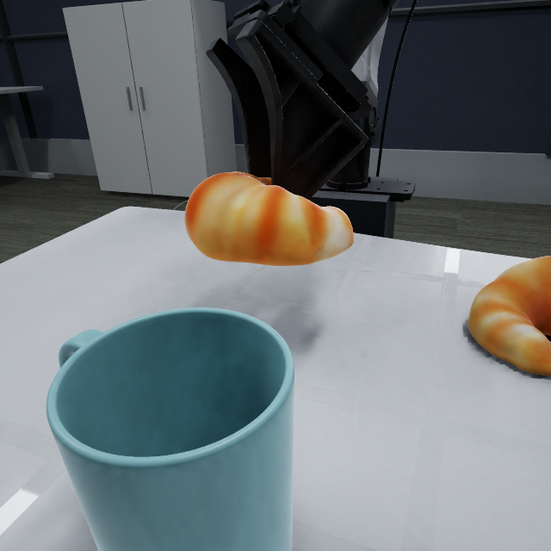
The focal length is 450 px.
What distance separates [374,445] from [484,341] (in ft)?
0.39

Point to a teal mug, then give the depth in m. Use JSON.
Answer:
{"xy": [176, 434], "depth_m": 0.199}

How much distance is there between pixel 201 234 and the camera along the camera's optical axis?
0.867ft

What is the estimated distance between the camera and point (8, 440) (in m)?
0.25

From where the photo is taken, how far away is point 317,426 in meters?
0.25

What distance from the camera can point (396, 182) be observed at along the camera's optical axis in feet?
2.29

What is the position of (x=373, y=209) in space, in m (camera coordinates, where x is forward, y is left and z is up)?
(0.636, -0.139, 0.094)

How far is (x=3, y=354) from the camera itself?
0.32m

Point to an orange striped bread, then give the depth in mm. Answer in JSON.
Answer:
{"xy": [245, 215], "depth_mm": 256}

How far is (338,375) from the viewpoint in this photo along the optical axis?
0.29m

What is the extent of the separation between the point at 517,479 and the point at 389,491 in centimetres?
6.3

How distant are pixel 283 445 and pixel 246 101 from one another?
25.6cm

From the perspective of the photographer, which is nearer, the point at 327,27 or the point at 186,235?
the point at 327,27

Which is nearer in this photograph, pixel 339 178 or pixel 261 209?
pixel 261 209

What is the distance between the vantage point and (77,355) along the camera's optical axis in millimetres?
152

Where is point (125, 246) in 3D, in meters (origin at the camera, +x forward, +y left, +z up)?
(0.504, 0.169, 0.033)

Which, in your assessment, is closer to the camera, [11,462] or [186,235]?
[11,462]

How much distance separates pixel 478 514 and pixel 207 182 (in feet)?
0.73

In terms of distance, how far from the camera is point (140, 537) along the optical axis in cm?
12.4
